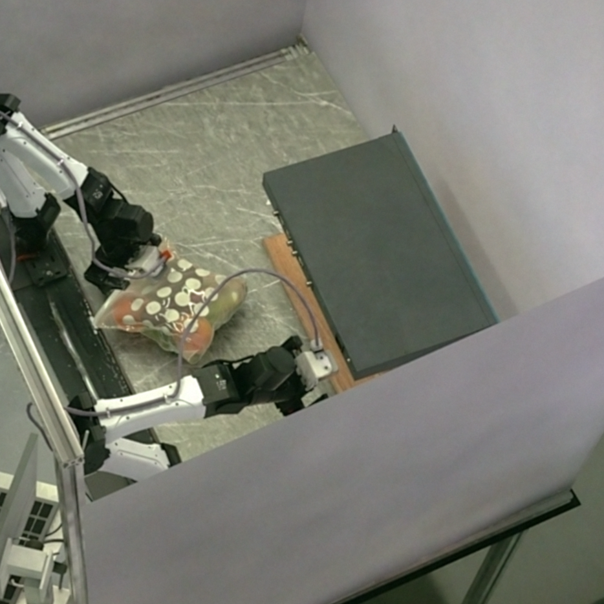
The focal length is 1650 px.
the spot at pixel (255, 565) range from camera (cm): 267
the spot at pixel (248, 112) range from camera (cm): 357
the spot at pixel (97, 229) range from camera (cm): 315
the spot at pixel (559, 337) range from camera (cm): 250
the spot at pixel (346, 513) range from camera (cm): 268
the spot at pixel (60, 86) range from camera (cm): 346
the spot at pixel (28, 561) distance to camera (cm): 234
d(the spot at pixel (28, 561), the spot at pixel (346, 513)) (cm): 58
